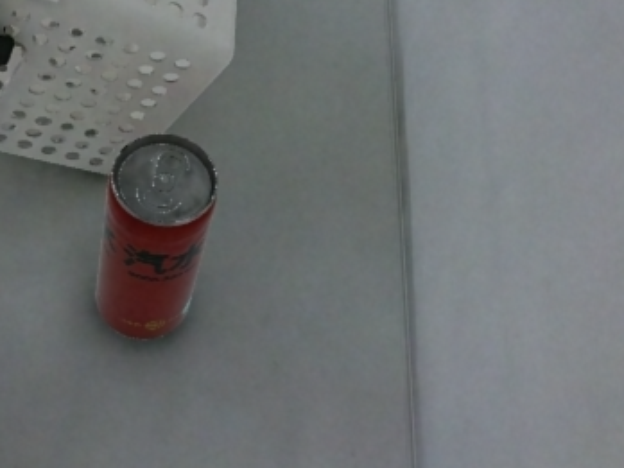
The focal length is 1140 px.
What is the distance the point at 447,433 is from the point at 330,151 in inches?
9.25

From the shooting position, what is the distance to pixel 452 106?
68.3 centimetres

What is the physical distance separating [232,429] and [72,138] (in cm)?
20.0

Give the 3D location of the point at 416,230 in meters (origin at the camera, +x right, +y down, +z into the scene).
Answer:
(0.067, -0.002, 0.735)

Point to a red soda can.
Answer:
(142, 286)

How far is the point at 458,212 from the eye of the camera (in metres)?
0.654

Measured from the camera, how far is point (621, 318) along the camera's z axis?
0.442m

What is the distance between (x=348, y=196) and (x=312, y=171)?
30mm

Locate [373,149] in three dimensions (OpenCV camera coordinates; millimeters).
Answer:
(43, -59, 800)

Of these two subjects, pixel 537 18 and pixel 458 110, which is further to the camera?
pixel 458 110

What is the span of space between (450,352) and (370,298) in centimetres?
10.8

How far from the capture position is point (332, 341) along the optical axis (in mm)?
721

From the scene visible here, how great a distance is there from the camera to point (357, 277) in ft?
2.453

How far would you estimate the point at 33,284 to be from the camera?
0.698 meters

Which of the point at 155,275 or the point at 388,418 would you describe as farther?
the point at 388,418

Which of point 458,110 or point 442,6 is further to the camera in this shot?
point 442,6

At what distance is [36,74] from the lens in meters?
0.630

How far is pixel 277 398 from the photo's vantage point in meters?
0.695
